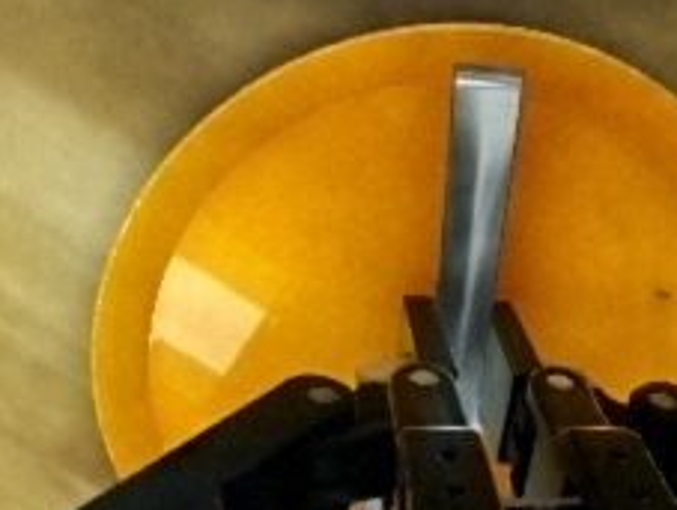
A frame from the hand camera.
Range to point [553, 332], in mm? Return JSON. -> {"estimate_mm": 176}
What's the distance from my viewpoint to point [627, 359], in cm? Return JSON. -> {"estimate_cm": 18}
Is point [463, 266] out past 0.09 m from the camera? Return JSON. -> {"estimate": true}
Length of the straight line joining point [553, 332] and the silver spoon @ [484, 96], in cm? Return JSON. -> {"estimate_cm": 7}
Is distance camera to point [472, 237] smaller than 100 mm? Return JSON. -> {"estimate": false}
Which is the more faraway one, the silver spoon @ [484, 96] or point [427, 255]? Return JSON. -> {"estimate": "point [427, 255]"}
